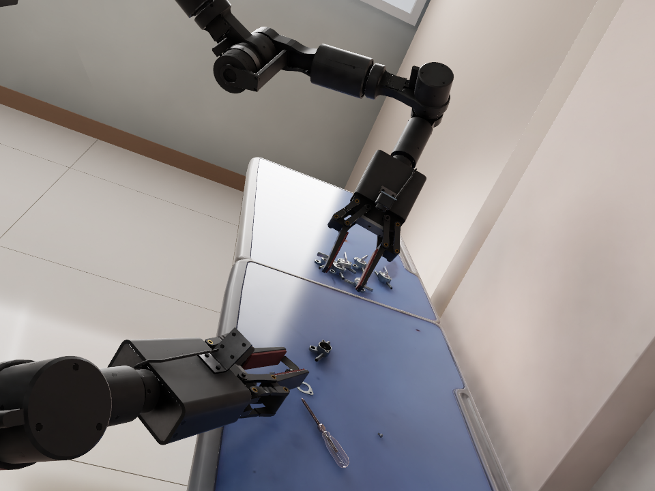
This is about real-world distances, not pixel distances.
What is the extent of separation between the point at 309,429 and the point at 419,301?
51.4 centimetres

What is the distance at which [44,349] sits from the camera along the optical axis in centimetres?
169.0

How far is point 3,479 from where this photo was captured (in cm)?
130.7

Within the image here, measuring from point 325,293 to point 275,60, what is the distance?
0.408 metres

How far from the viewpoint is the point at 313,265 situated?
3.610 feet

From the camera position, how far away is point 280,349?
2.344 ft

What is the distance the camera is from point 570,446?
750 mm

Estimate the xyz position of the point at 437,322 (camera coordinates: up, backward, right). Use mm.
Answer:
(-144, -1099, 206)

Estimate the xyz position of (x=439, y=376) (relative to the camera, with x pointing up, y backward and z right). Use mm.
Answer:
(-204, -918, 174)

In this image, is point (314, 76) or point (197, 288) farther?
point (197, 288)

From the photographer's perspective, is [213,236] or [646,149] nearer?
[646,149]

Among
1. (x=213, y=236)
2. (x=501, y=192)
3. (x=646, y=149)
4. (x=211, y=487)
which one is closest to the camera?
(x=211, y=487)

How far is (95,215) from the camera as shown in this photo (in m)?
2.456

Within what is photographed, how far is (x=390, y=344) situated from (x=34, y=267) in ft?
4.920

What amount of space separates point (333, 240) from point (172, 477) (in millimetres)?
744

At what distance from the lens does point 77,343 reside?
176.3 cm

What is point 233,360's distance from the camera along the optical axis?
580 mm
